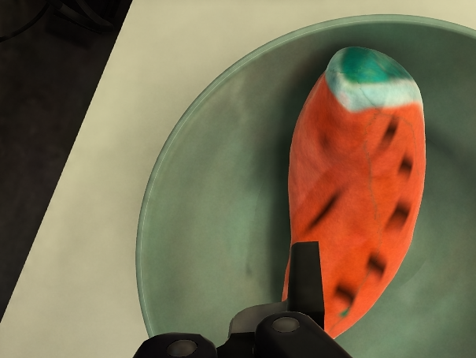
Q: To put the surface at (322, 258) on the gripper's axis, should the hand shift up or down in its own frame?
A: Down.
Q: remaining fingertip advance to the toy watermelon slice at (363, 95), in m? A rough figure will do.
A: 0.04 m.
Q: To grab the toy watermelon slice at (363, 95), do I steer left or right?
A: Left.
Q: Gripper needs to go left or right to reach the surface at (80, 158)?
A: Left.
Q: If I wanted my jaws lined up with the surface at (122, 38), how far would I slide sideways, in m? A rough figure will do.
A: Left: 0.12 m.
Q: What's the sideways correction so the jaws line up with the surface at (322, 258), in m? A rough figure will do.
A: Left: 0.03 m.
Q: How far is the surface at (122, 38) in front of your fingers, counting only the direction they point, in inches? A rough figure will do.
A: 6 in.
